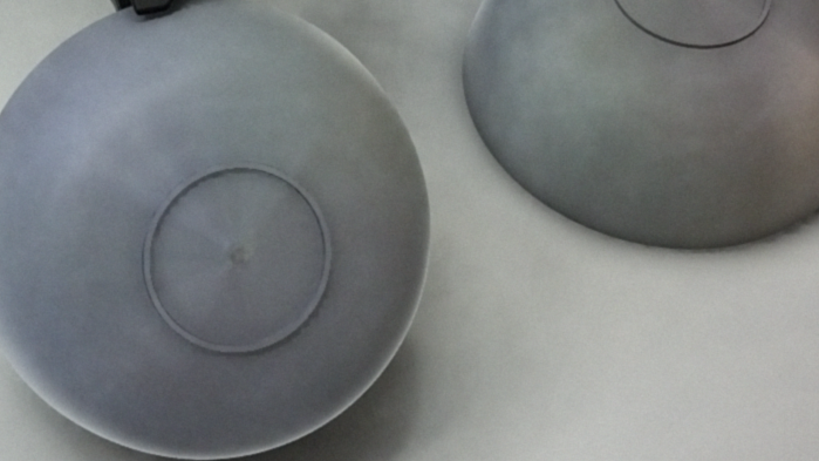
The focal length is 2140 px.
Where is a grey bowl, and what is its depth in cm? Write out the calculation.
Location: (173, 266)
Endpoints: (36, 393), (363, 65)
Apparent span = sqrt((363 - 36)^2 + (393 - 65)^2) = 463 px
Real span: about 16.2 cm
Depth = focal length * real span / apparent span = 2140 * 16.2 / 463 = 74.9 cm
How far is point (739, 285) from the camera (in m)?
0.854
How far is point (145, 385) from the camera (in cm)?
72.7
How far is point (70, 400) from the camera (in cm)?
74.1
